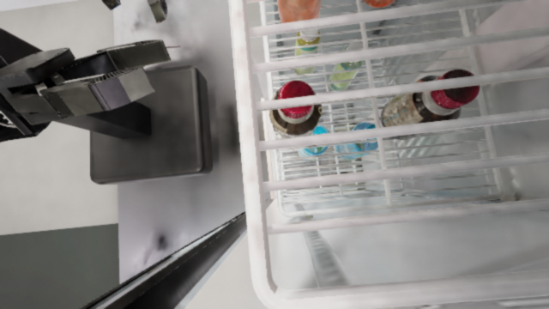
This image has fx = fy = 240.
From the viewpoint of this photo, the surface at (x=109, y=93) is 21.6 centimeters away.
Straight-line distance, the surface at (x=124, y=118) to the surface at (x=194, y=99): 33.2 centimeters.
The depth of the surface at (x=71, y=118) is 83.3 centimeters.
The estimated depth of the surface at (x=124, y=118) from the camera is 100.1 centimeters.
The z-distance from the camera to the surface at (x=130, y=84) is 22.3 centimeters.
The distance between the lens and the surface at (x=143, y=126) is 113.2 centimeters.
